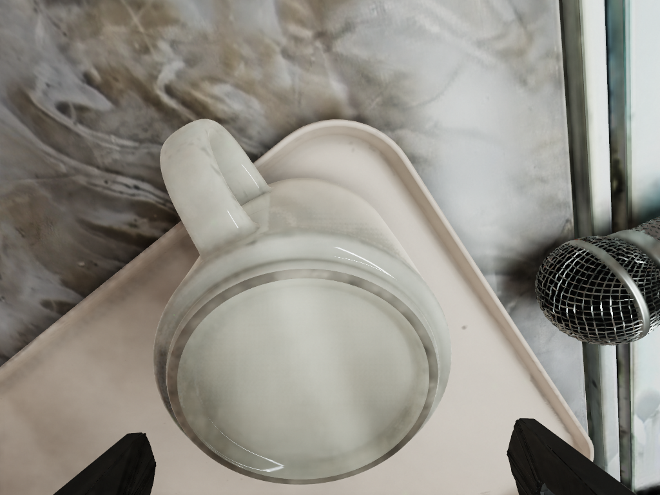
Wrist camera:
Prompt: to reach the white mug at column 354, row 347 the gripper should move how much each direction in its frame
Report lengths in cm.
Response: 0.6 cm to the right / 1.9 cm up / 1.3 cm forward.

Prompt: What's nearer the fingertips, the glittery microphone or the spot at column 298, row 321?
A: the spot at column 298, row 321
B: the glittery microphone
Response: A: the spot at column 298, row 321

Prompt: From the wrist camera, does the spot at column 46, row 154 show up left or right of the gripper?
A: left
B: right
Response: A: left

Prompt: Would a 20 cm advance of the TCP along its approach vector fall short of the spot at column 46, row 154?
A: Yes
B: No
Response: B: No

Prompt: Is the spot at column 25, row 385 to the gripper's left or to its right?
A: left
B: right
Response: A: left

